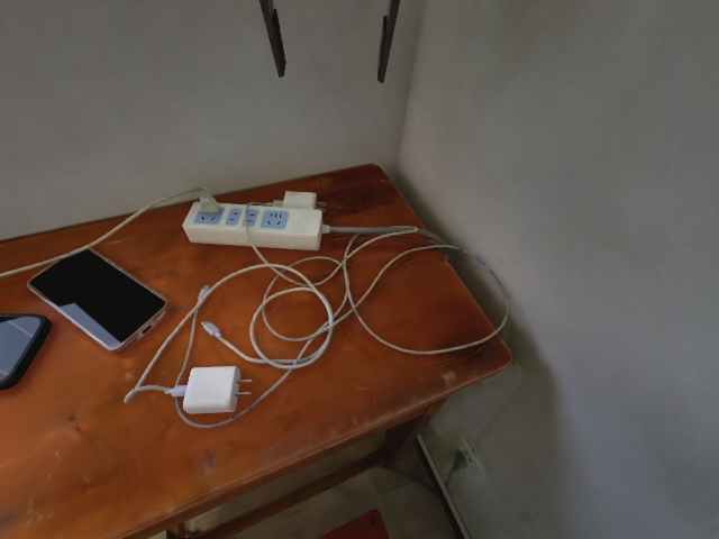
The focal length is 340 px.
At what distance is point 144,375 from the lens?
35.8cm

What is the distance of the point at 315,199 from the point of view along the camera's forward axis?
51.1cm

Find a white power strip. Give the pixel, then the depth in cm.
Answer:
(308, 234), 45.7 cm

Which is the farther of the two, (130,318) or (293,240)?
(293,240)

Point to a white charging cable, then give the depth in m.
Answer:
(132, 392), 0.324 m

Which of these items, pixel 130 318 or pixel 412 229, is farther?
pixel 412 229

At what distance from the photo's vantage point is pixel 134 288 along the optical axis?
41.5 centimetres

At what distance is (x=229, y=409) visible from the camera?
334 millimetres

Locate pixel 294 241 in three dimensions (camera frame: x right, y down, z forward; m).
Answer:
(-0.088, -0.038, 0.468)

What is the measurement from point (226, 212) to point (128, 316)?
17.5 centimetres

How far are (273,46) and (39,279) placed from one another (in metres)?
0.391

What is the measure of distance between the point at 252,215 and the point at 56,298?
244 millimetres

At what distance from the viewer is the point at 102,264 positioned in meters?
0.434

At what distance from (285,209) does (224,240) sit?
0.095 meters

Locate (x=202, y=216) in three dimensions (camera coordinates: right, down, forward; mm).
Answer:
(-214, -73, 467)

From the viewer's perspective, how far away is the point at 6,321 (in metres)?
0.380

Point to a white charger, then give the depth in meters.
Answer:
[297, 199], 0.506 meters

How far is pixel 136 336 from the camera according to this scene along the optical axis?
38.0cm

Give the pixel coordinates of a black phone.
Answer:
[111,322]

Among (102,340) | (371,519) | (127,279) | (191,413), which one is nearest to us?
(191,413)

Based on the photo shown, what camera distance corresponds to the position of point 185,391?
1.112 feet
